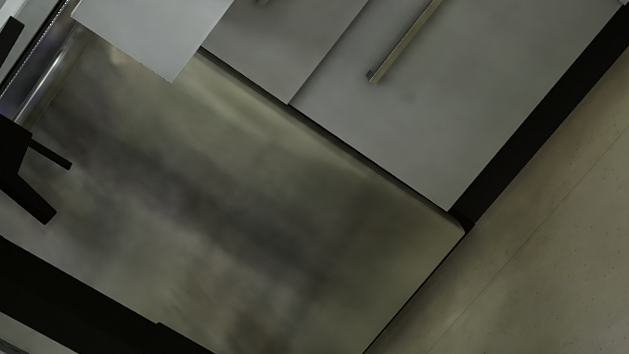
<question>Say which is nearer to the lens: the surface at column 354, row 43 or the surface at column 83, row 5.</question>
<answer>Should be the surface at column 83, row 5.</answer>
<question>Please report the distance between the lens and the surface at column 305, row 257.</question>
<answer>Its depth is about 1.82 m.</answer>
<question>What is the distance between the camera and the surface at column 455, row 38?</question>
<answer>The camera is 1.70 m from the surface at column 455, row 38.</answer>
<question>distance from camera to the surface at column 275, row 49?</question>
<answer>I'd say 1.65 m.</answer>
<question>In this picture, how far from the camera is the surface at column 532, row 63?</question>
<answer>1.73 m or so.</answer>
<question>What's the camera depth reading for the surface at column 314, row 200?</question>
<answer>Roughly 1.77 m.</answer>
